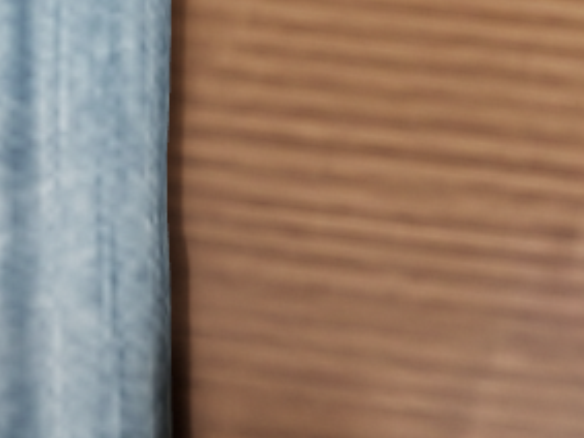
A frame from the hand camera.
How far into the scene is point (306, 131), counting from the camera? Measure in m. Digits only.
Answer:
0.086
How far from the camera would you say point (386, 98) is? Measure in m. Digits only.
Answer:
0.086
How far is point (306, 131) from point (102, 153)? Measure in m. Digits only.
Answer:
0.015
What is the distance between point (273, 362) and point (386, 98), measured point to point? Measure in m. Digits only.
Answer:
0.021
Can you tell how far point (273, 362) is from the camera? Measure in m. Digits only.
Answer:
0.085
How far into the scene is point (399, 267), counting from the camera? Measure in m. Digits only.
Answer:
0.085
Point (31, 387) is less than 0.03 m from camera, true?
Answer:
No
